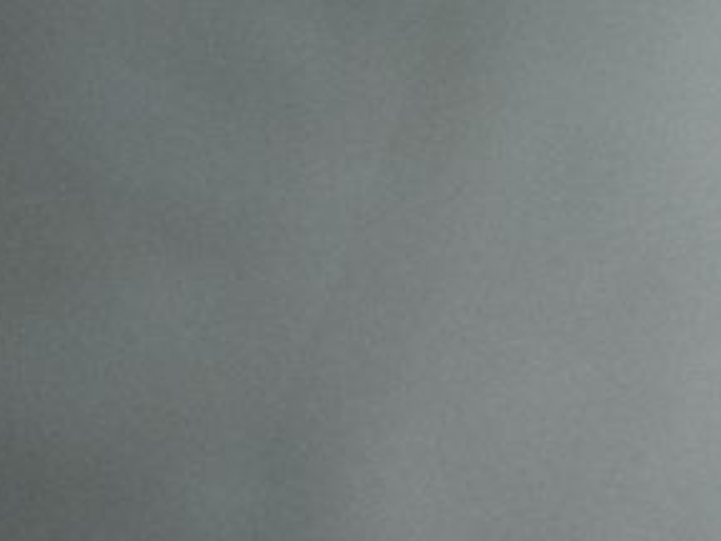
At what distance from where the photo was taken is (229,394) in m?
0.669

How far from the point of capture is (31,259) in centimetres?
60.7

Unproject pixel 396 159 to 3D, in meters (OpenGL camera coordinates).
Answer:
(0.017, 0.054, -0.734)

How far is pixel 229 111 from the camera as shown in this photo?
0.669m

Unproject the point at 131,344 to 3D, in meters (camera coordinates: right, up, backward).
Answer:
(-0.094, -0.030, -0.637)

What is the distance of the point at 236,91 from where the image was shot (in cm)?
67.2

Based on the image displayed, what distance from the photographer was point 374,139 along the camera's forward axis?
72.5 centimetres

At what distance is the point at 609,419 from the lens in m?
0.835

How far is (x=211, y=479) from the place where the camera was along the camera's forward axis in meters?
0.663

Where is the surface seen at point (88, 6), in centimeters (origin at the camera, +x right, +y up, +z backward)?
(-11.1, 10.8, -62.4)

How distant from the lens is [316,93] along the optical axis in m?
0.702

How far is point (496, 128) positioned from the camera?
0.779 metres

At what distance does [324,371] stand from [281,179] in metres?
0.091
